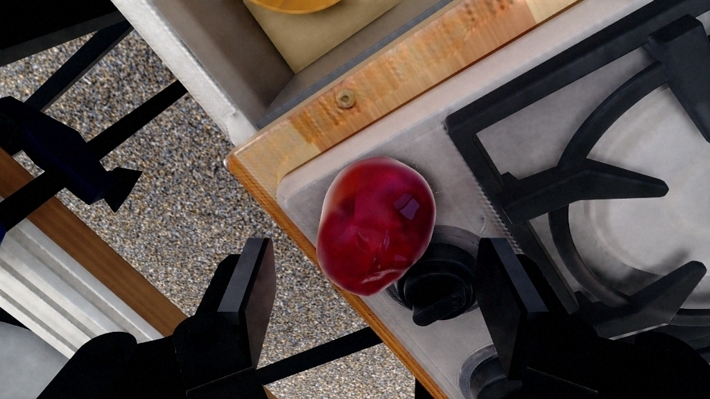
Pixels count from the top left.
<question>Give me the range from the camera to the surface at [659, 195].</question>
<answer>144 mm.</answer>
<question>Is the tool tip left of the surface at [80, 298]?</question>
<answer>Nope.</answer>
<question>Give the horizontal offset in the image from the fingertips to the surface at [659, 195].</question>
<answer>88 mm right.</answer>
<question>To grab the surface at [44, 4], do I steer left or right?</question>
<answer>Left.</answer>
